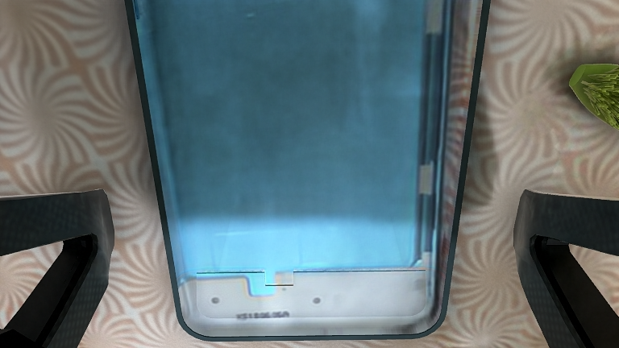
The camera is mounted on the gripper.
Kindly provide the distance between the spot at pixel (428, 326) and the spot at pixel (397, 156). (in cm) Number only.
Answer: 5.2
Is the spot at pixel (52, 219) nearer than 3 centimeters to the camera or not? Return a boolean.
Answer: False
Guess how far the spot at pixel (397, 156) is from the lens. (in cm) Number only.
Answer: 10.3
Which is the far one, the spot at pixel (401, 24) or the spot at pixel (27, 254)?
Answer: spot at pixel (27, 254)
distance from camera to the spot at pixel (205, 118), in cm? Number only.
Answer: 9.9
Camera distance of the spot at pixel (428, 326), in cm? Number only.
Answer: 11.8
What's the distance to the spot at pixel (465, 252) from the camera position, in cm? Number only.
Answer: 11.5
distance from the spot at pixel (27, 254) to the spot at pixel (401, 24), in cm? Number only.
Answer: 11.6
